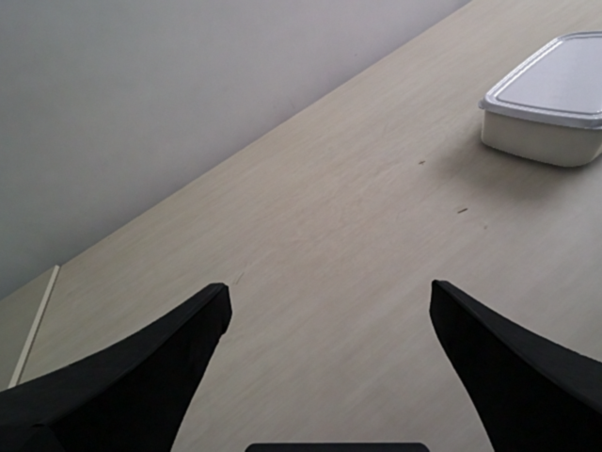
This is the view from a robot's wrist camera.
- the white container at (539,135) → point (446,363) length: 265 mm.
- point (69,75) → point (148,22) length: 155 mm.
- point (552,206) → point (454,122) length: 200 mm.
